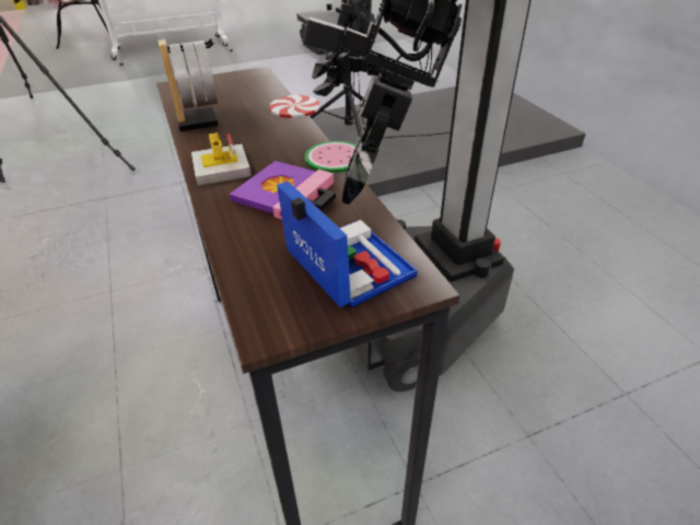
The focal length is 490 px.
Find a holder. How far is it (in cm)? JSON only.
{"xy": [209, 161], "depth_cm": 103.3}
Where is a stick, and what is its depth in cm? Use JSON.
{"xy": [353, 236], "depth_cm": 83.7}
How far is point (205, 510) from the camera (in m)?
1.40
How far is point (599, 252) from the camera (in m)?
2.23
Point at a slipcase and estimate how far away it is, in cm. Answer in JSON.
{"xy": [252, 193], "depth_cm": 95.7}
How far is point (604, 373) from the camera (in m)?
1.73
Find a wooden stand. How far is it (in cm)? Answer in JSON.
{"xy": [210, 119], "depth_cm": 121.9}
